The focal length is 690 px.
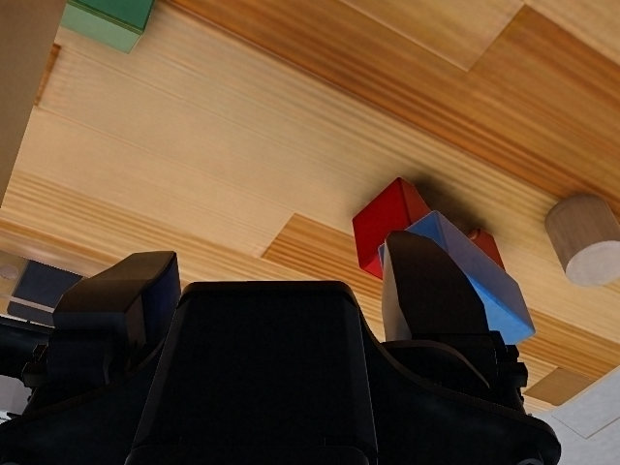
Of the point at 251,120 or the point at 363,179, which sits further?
the point at 363,179

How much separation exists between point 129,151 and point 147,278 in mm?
130

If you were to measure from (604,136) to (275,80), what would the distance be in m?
0.135

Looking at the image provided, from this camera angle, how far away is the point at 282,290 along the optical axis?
4.25 inches

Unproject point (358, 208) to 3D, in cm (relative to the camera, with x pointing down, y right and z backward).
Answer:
(-1.0, 2.1, -29.7)

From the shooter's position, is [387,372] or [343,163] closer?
[387,372]

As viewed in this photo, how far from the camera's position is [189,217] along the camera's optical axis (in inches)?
11.60

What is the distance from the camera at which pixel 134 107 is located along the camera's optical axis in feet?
0.838

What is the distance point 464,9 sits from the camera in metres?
0.237

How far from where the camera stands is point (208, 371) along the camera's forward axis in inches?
3.61

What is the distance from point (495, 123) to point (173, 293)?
0.520 ft

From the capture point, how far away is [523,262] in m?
0.327

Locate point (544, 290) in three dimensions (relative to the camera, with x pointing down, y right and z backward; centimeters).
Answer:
(2.9, 11.6, -34.2)

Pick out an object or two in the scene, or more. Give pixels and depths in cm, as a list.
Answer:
- cylinder [593,245]: 27.8 cm

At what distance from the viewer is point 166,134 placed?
264 mm

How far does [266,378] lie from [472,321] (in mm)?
62

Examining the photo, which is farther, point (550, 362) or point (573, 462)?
point (573, 462)

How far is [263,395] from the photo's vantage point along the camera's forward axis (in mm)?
87
